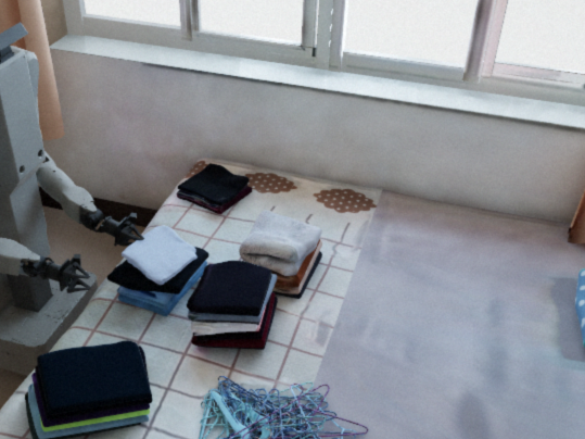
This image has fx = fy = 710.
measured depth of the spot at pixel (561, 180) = 3.08 m
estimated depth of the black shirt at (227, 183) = 3.24 m
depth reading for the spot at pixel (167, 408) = 2.24 m
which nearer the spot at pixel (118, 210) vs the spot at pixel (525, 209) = the spot at pixel (525, 209)
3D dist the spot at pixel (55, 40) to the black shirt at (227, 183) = 1.14 m
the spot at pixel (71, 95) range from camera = 3.55 m
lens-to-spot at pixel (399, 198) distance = 3.29 m
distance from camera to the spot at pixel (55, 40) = 3.48 m
